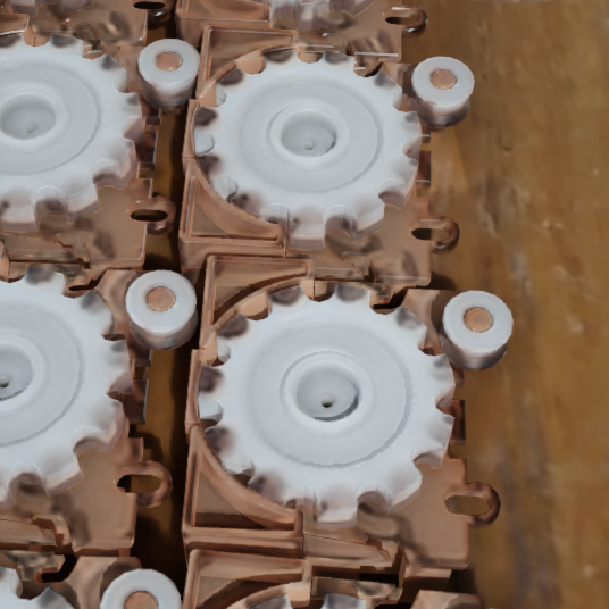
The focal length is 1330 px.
the notched wheel @ (x=261, y=142) camera distance ... 27 cm.
deeper of the spot at (x=405, y=284) and the spot at (x=164, y=142) ... The spot at (x=164, y=142).
range to the spot at (x=7, y=359) ... 25 cm.
the spot at (x=125, y=526) camera distance ... 23 cm.
estimated depth of the spot at (x=189, y=435) ... 24 cm.
the spot at (x=27, y=436) distance from lens ... 23 cm.
